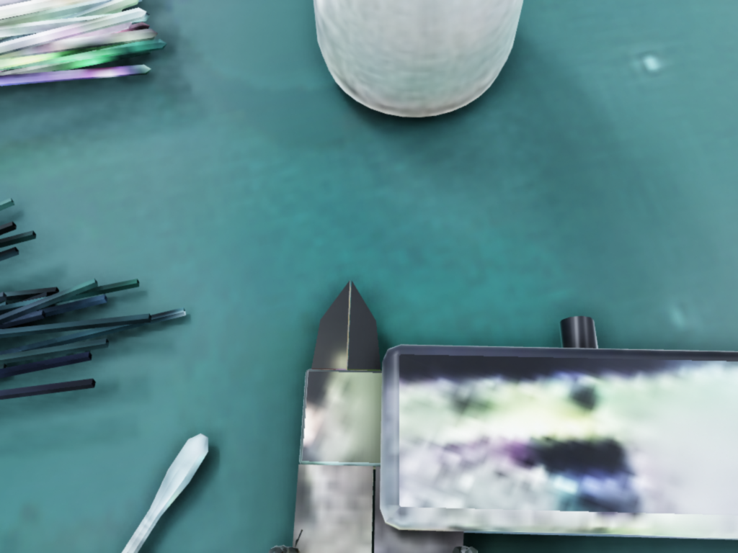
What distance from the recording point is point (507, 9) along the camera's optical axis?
0.11m

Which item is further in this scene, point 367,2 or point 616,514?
point 367,2

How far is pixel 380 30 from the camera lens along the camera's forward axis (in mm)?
110

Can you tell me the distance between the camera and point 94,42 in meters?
0.13

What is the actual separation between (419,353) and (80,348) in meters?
0.06

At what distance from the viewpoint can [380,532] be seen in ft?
0.30

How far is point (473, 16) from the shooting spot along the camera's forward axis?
0.11 metres

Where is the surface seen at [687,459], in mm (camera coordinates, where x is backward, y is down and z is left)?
(-87, 27, -47)

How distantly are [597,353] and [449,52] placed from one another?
6.3 centimetres

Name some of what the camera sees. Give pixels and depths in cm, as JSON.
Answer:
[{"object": "cotton swab", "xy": [184, 462], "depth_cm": 10.4}]

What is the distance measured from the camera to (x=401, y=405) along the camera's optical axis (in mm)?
91

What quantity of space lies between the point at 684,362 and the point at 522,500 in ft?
0.11

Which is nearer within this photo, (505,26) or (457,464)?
(457,464)

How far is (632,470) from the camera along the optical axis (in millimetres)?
86

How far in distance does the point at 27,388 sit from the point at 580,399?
94 millimetres

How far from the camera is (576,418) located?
90mm

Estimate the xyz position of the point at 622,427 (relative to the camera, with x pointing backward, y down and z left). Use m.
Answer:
(-0.089, 0.023, -0.038)

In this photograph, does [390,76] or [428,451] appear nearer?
[428,451]
